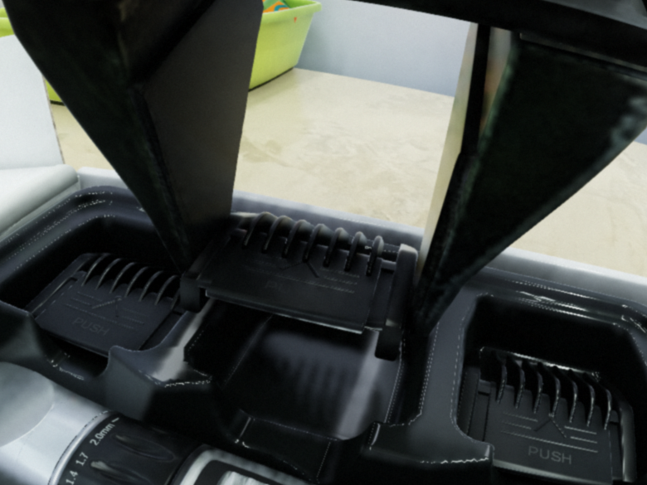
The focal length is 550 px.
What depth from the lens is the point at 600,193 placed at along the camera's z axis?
0.396 m

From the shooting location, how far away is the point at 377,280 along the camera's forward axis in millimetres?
121

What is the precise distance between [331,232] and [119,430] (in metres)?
0.077

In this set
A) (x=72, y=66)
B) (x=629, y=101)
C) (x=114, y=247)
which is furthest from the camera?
(x=114, y=247)

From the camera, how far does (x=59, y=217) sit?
0.545ft

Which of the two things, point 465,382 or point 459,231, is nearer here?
point 459,231

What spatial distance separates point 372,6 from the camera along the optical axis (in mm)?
652

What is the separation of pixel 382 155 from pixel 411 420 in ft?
1.032

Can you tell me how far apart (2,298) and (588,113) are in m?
0.145

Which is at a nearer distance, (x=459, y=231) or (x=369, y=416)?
(x=459, y=231)

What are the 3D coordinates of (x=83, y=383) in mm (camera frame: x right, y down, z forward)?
(-60, 35, 126)

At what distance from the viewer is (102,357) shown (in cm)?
13.8

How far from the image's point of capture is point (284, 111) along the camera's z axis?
48.0 centimetres

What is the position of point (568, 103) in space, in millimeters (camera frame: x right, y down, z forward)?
(31, -18, 64)

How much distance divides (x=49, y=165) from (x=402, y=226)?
12.9cm

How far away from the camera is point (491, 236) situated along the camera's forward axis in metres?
0.088

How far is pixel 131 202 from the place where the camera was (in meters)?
0.178
